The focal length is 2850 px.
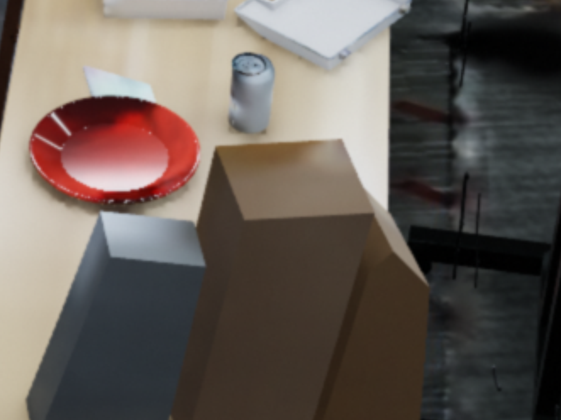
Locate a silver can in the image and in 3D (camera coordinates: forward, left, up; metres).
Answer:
[251, 107], at (4.355, 0.044, 0.157)

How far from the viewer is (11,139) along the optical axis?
4345 millimetres

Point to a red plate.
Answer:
(146, 165)

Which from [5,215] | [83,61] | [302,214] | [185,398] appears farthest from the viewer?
[83,61]

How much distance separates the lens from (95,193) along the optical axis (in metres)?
4.240

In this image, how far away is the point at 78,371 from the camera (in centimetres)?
375.7

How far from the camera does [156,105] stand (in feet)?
14.429

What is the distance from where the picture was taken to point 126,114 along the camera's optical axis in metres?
4.394

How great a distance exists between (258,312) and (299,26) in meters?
1.033

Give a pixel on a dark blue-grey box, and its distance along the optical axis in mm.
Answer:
(133, 297), 3670 mm

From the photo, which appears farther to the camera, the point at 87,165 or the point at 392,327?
the point at 87,165

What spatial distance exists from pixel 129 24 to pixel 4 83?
1259mm

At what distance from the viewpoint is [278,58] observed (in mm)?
4554

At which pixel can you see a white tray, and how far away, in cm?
(348, 14), 465.7 cm

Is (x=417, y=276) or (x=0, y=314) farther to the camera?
(x=0, y=314)

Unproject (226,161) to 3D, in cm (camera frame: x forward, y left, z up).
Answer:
(366.8, 7.0, 6.2)

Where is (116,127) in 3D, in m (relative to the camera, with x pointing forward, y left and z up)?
(4.378, 0.252, 0.126)

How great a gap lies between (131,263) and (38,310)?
1.500 feet

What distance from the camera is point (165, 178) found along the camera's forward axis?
4287 millimetres

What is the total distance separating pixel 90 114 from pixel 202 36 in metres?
0.290

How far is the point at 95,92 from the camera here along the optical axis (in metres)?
4.447

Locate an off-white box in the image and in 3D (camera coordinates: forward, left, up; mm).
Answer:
[148,5], at (4589, 213, 329)
